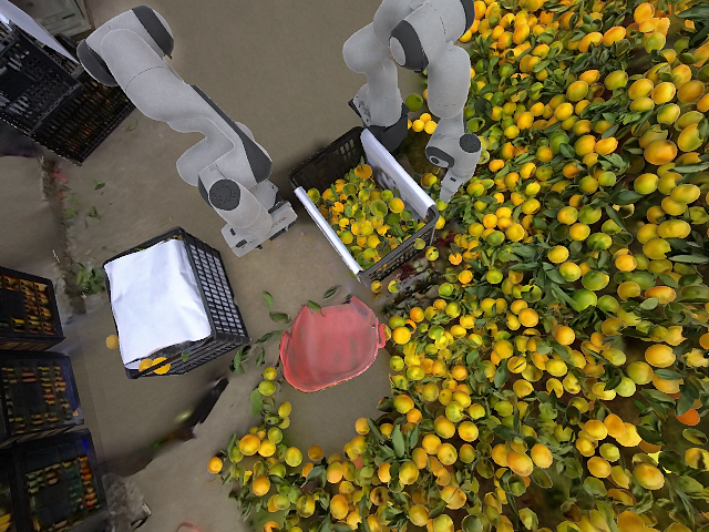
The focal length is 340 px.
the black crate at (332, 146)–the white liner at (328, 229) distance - 0.34 metres
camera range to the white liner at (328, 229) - 1.21 metres
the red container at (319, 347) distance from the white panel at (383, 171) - 0.76 metres
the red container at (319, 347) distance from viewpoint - 1.39 metres
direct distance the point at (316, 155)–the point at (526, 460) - 1.19 metres
